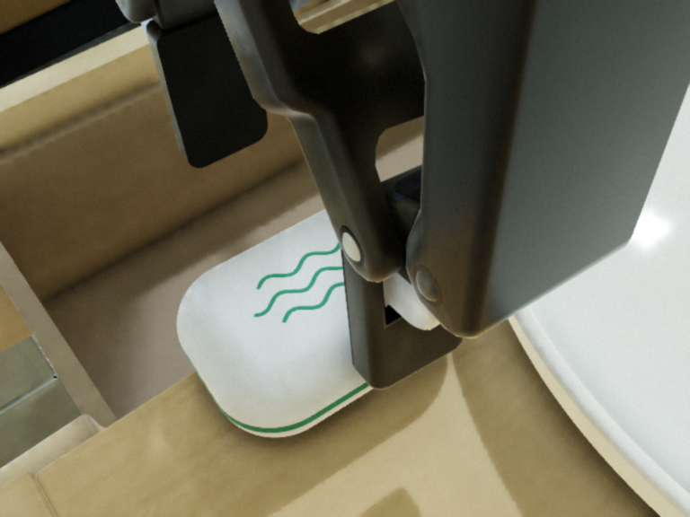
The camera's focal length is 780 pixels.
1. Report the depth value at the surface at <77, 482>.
165 mm.
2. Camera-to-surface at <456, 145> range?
73 mm.
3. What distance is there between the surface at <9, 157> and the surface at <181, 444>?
246 mm.
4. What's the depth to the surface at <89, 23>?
1584 mm.
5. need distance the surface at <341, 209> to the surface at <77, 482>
97 mm.
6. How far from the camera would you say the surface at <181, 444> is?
169 mm.
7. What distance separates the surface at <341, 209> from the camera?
106 mm.
